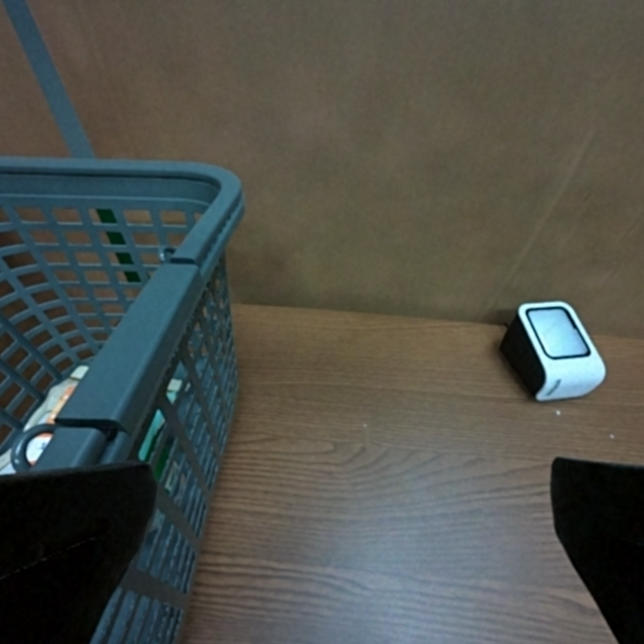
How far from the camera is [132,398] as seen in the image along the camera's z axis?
0.104 metres

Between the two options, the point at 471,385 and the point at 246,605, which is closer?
the point at 246,605

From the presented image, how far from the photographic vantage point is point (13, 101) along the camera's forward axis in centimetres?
33.2

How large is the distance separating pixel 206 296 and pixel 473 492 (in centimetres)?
35.1

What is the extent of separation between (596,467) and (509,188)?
45.1cm

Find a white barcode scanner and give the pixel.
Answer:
(545,350)

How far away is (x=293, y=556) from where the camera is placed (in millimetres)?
292

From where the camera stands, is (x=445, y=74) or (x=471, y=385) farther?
(x=471, y=385)

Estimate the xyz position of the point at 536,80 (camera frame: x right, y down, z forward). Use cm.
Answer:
(23.3, -26.2, 32.7)

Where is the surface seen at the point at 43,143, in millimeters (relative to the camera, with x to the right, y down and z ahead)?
(-338, -217, 367)

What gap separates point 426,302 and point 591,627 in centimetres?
40.3

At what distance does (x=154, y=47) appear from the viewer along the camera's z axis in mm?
335

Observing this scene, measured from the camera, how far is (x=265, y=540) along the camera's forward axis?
0.301 m

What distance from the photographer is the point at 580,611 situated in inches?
10.62

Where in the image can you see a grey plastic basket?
(136, 369)

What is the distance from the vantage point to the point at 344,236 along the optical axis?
0.464m

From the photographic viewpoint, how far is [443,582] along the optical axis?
0.281m

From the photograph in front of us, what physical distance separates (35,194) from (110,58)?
19.1 centimetres
